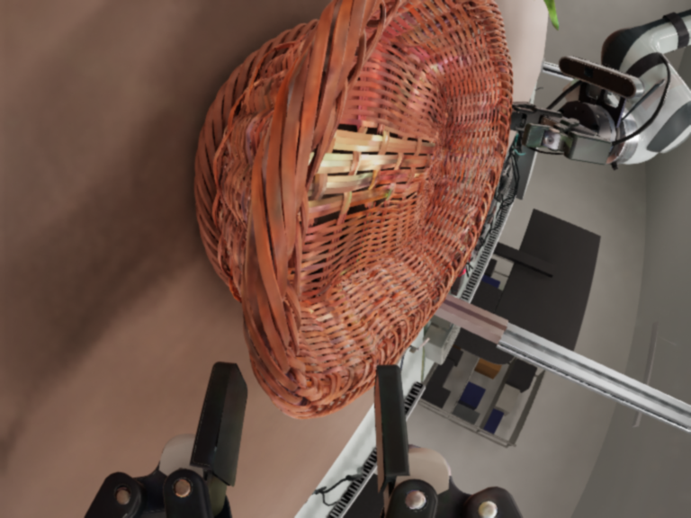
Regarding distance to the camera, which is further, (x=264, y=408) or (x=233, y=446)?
(x=264, y=408)

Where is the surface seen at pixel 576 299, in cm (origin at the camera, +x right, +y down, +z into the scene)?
(89.9, 16.0, 114.4)

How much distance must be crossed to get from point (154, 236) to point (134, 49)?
0.230ft

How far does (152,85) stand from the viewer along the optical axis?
0.314ft

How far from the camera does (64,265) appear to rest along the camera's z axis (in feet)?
0.300

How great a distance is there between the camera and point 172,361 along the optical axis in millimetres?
152

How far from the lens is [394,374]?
101 mm

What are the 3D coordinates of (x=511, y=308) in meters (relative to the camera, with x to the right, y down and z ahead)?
(0.622, 0.184, 1.194)

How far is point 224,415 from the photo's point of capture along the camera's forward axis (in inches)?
3.60

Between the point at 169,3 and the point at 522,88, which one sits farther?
the point at 522,88

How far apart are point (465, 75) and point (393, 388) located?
0.860ft

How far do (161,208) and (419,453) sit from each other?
0.122 meters

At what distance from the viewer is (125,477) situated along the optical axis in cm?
6.9

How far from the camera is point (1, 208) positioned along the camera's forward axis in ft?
0.216

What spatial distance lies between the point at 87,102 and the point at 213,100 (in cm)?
5.1

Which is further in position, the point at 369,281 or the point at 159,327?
the point at 369,281

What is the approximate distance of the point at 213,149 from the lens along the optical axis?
0.120 metres
